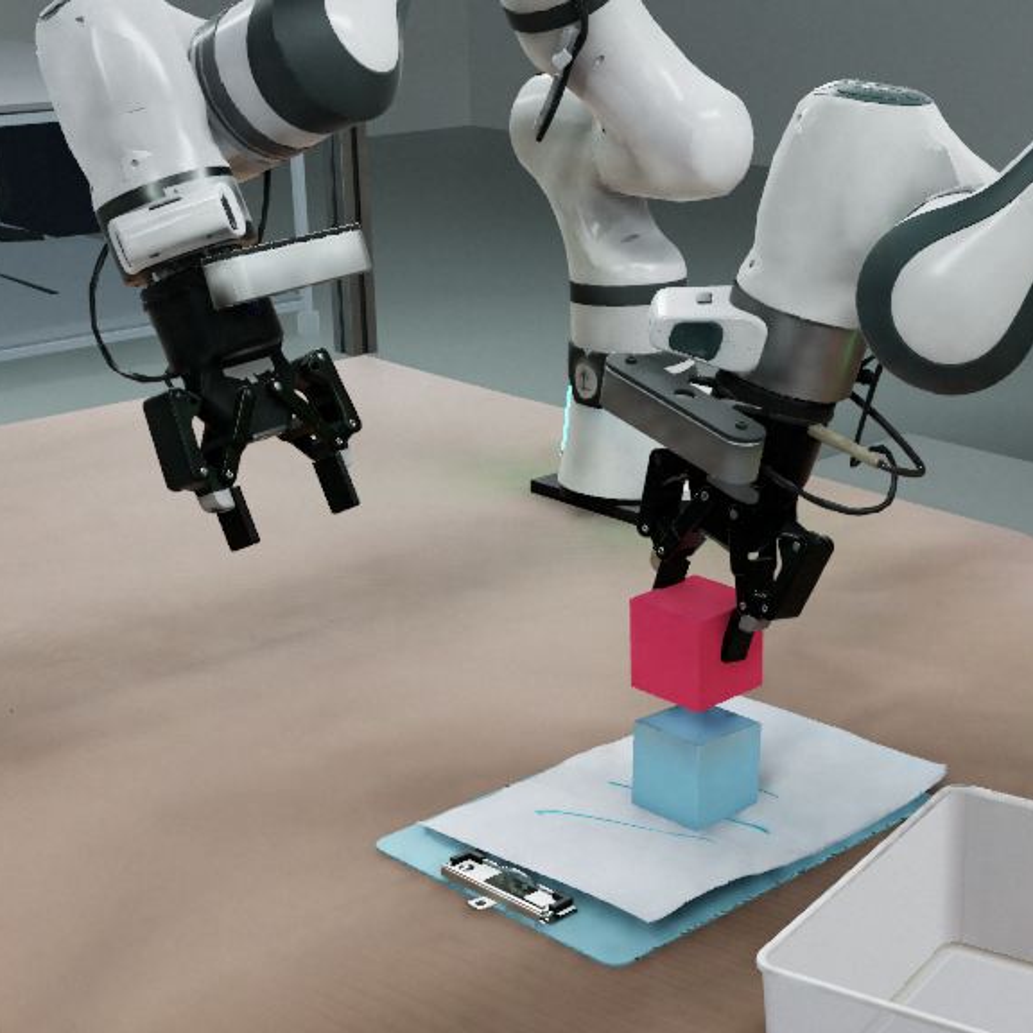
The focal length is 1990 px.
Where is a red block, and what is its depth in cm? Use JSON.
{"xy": [684, 637], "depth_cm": 125.0}
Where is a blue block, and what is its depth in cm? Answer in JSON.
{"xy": [705, 761], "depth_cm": 127.7}
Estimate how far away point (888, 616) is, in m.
1.687
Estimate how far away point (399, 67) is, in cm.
125.6
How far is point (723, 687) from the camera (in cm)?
127.4
